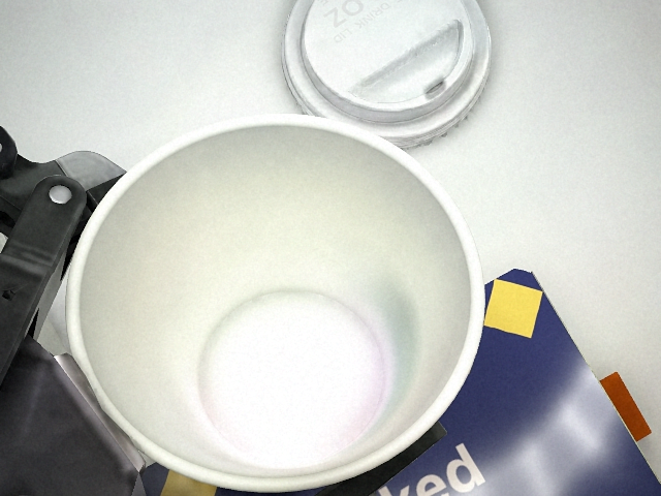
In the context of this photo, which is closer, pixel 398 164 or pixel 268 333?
pixel 398 164

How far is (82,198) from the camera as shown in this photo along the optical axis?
0.23m

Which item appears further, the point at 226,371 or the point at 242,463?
the point at 226,371

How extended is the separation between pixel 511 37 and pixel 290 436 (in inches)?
8.51

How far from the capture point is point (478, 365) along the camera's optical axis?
35.9 centimetres

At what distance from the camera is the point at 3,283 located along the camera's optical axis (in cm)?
20.6

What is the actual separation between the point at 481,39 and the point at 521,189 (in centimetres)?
6.7

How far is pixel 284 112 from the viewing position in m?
0.43

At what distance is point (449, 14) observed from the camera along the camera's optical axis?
0.43 metres

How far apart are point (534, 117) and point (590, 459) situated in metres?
0.15

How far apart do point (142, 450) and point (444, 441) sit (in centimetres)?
16.6

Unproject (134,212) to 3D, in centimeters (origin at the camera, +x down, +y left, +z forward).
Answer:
(-0.8, 4.6, 23.7)

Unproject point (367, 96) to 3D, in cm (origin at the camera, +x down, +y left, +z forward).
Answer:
(-6.3, -1.5, 42.1)

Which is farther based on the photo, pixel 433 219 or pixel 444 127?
pixel 444 127

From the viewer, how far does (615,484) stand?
1.144ft

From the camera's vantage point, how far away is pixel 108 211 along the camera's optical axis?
0.23 meters

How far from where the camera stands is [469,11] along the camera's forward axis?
0.44m
